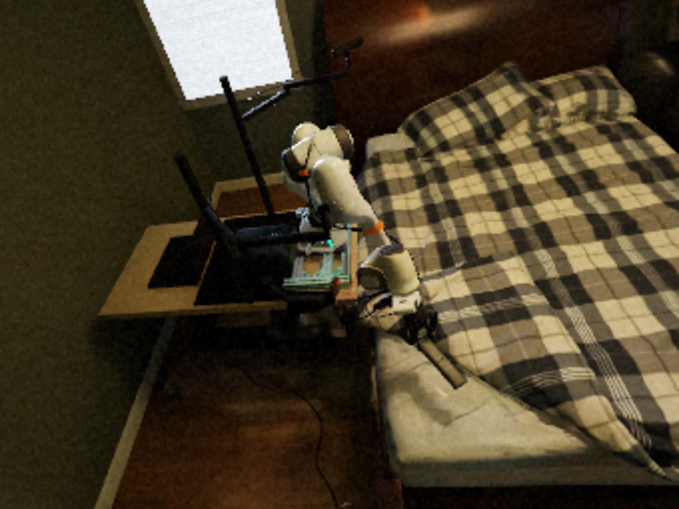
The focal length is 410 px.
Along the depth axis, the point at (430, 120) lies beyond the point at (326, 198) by 129 centimetres.
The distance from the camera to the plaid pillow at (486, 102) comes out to 239 centimetres.
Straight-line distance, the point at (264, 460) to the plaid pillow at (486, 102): 223 centimetres.
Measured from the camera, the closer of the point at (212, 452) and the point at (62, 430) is the point at (62, 430).
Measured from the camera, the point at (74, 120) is 196 centimetres away.
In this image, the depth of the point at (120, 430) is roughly 196 centimetres.
